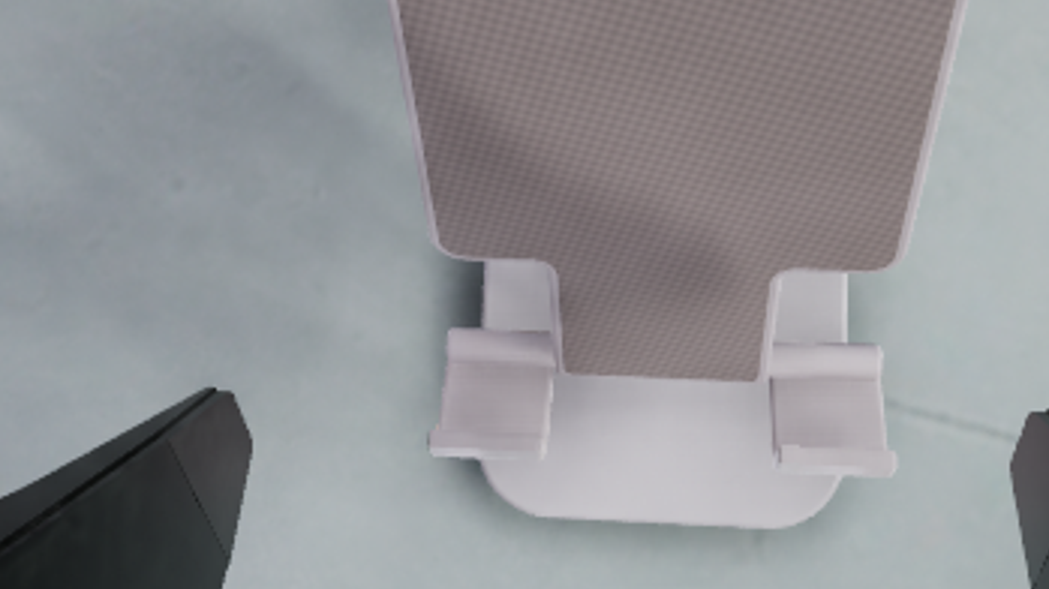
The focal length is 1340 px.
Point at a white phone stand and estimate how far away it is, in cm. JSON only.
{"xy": [647, 13], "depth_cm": 14.8}
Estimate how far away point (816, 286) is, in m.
0.234
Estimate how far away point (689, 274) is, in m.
0.183
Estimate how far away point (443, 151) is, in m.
0.168
